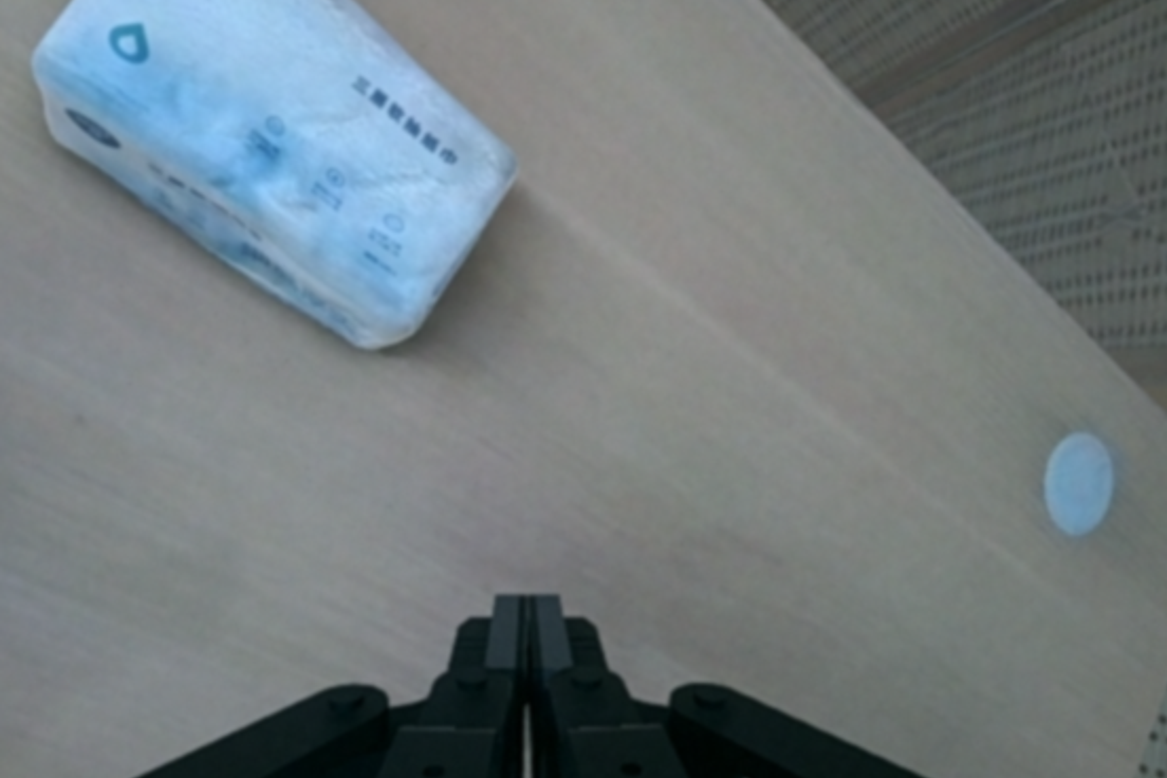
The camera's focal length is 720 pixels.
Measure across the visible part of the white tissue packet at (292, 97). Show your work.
Real size ~ 11.5 cm
Edge pixels: (190, 238), (360, 6)
Size in the image = sqrt((360 - 190)**2 + (238 - 6)**2) = 288 px
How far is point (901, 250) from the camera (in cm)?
46.0
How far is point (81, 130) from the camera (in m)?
0.264
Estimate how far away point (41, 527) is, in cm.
29.4
